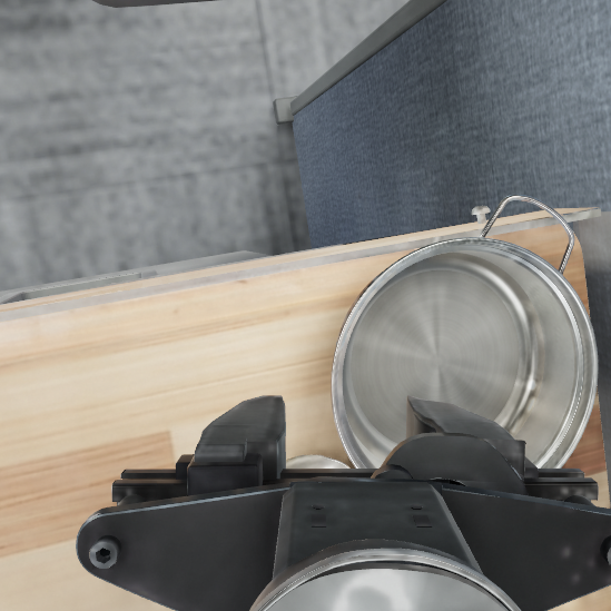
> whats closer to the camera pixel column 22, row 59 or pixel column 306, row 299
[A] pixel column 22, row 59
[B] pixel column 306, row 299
B
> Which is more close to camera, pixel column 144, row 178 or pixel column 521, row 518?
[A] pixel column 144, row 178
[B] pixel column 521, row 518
B
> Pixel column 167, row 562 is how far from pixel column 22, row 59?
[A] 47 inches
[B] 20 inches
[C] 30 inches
C
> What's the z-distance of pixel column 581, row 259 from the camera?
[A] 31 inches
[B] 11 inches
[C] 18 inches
B
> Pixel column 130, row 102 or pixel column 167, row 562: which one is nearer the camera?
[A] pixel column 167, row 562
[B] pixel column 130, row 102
A
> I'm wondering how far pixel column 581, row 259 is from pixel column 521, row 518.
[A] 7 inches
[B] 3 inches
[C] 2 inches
A
